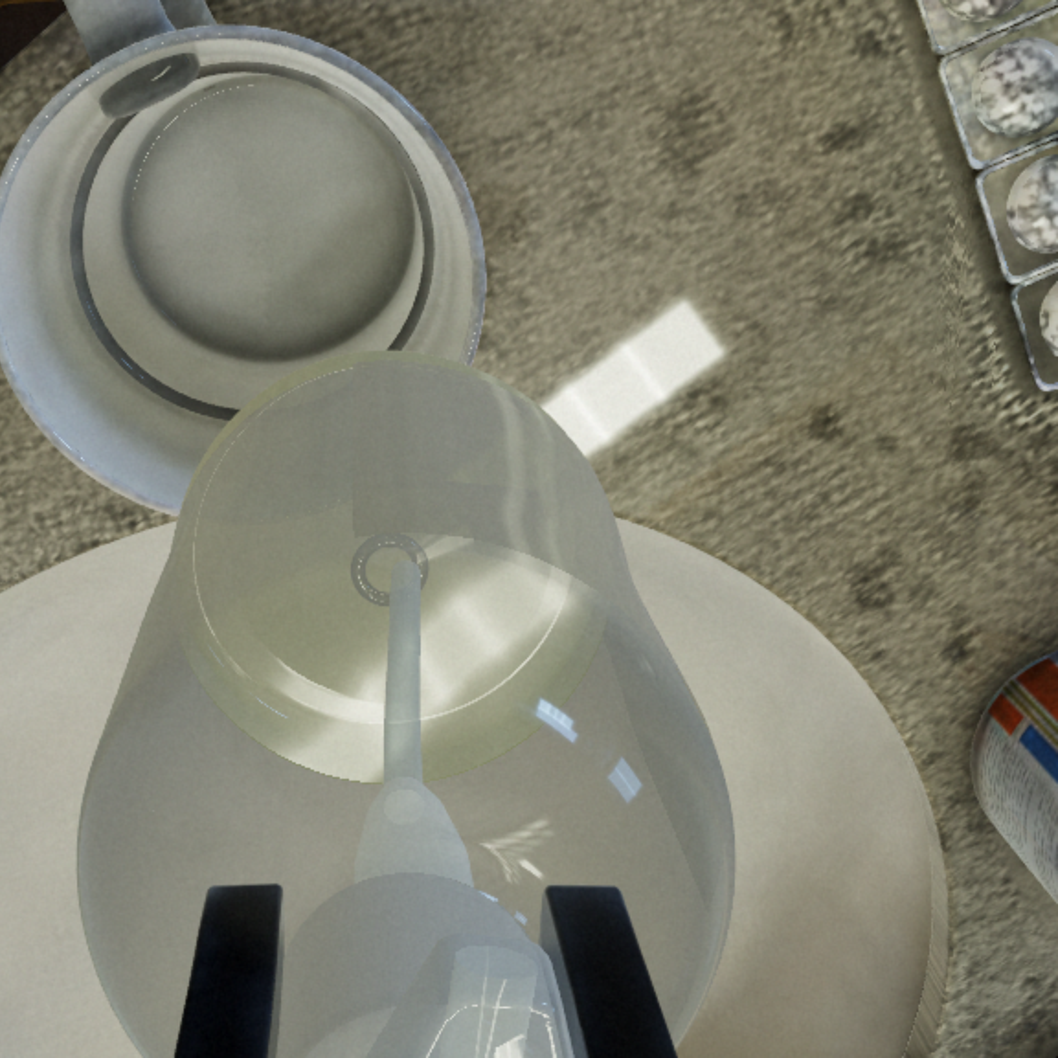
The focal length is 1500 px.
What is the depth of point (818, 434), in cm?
39.2
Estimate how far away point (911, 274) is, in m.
0.378
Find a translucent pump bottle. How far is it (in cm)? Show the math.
Pixel: (318, 667)
Edge pixels: (112, 707), (694, 696)
Span in the image = sqrt((694 - 112)^2 + (707 - 696)^2) = 582 px
Actual span: about 6.1 cm
Distance = focal length * actual span / span in the image = 1500 * 6.1 / 582 = 15.7 cm
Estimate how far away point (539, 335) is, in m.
0.385
